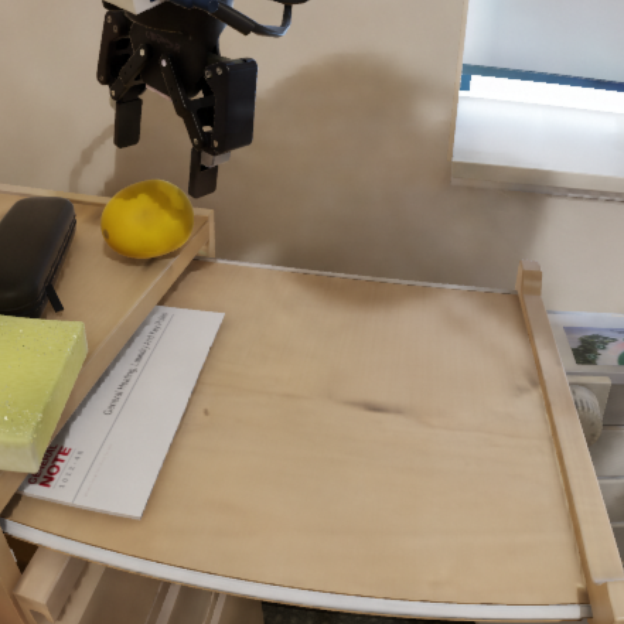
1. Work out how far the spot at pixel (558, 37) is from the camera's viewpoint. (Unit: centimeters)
89.4 cm
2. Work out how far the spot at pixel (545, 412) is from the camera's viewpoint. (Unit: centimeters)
42.0 cm
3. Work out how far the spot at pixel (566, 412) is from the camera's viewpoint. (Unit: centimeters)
40.7 cm
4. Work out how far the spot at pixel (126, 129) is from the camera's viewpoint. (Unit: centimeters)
48.4 cm
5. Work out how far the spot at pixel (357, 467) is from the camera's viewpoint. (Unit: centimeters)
37.8 cm
